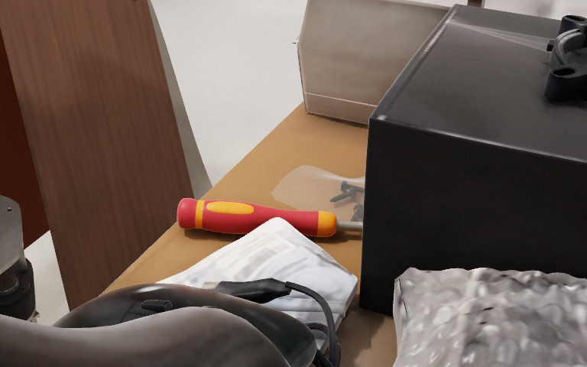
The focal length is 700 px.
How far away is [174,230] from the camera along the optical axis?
0.417 meters

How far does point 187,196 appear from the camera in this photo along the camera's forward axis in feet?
6.399

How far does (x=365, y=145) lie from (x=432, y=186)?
207 mm

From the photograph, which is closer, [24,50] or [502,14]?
[502,14]

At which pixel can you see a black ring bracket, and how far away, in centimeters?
(565, 74), 32.3 centimeters

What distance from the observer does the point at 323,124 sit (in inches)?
21.25

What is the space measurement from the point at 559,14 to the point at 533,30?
0.306 meters

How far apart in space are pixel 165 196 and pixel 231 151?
53.8 cm

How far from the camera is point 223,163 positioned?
2.306m

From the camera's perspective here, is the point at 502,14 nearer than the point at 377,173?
No

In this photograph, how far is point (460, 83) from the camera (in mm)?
338

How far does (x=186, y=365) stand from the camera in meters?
0.071

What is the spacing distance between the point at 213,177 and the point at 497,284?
1980 mm

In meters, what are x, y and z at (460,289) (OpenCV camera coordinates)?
(0.066, 0.042, 0.278)

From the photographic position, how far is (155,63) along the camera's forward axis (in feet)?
6.362

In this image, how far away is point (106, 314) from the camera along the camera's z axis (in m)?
0.274

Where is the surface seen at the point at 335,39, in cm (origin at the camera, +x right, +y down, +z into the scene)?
(3.0, -10.2, 49.5)

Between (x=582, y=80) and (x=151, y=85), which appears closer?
(x=582, y=80)
